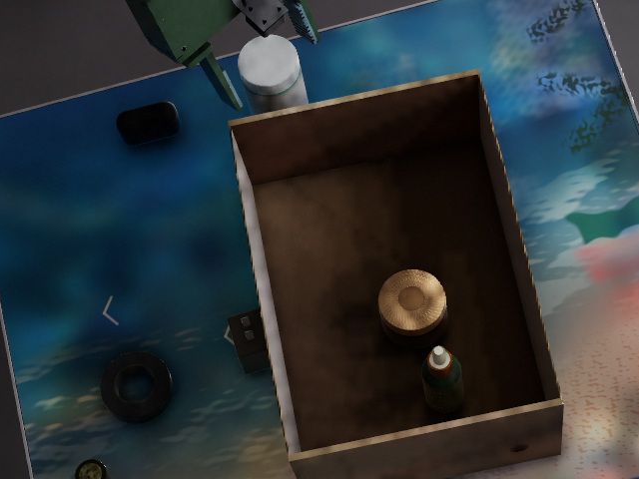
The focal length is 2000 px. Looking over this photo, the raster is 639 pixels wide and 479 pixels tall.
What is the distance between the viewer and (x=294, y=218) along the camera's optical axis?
1703 millimetres

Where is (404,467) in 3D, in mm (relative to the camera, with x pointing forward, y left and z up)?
(1550, -66, -177)

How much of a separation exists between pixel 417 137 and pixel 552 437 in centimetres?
29.8

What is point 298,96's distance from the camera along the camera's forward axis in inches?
66.21

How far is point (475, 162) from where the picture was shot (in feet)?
5.60

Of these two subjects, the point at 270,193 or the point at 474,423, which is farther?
the point at 270,193

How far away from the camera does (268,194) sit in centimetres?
171.6

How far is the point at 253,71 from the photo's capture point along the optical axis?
1652mm

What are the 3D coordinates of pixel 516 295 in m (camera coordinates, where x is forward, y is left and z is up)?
(1.650, -0.163, -0.047)

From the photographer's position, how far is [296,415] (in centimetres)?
162.4

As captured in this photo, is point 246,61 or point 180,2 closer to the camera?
point 180,2

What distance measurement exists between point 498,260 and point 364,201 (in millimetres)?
127

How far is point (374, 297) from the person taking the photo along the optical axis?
1662 millimetres

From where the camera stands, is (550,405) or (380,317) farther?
(380,317)

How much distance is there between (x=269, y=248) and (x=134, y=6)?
25.8cm

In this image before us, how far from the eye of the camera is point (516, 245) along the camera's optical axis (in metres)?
1.60

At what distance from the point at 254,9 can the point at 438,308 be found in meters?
0.28
